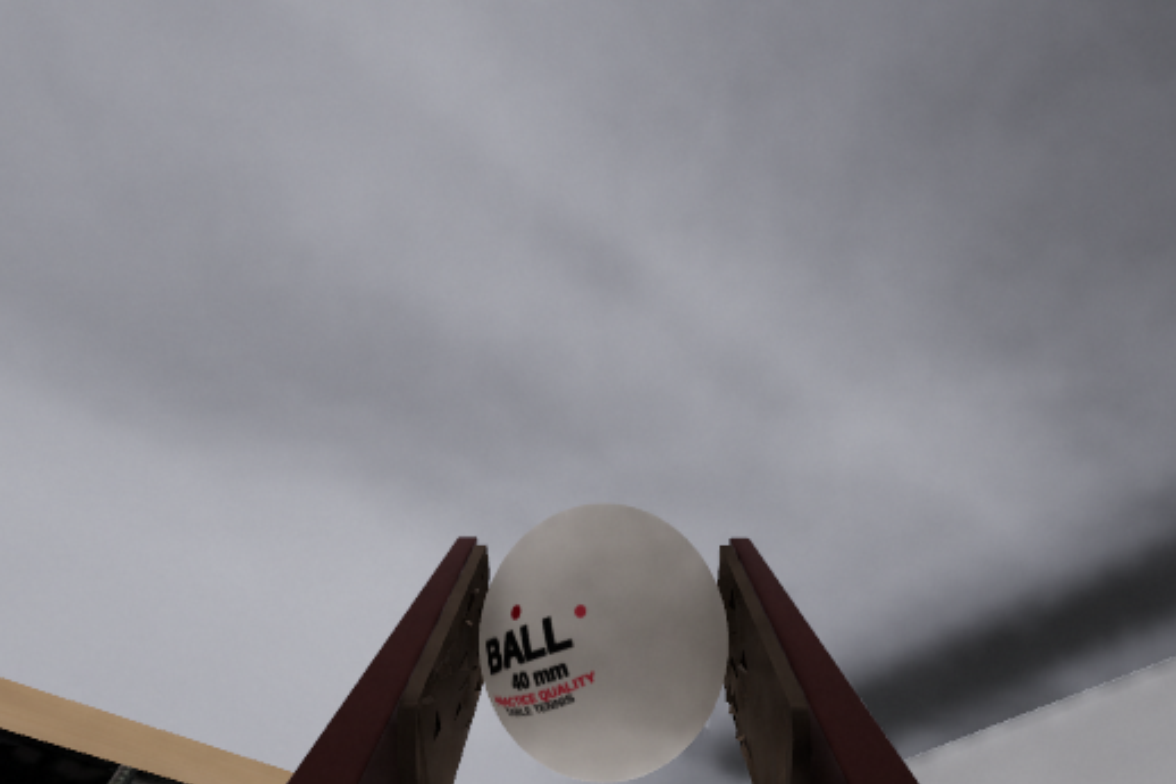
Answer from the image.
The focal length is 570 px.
**Give me the width of the white ping pong ball, please.
A) 0.116 metres B) 0.037 metres C) 0.207 metres D) 0.065 metres**
B

**Depth to the white ping pong ball, please.
A) 0.012 metres B) 0.022 metres C) 0.041 metres D) 0.076 metres**
D

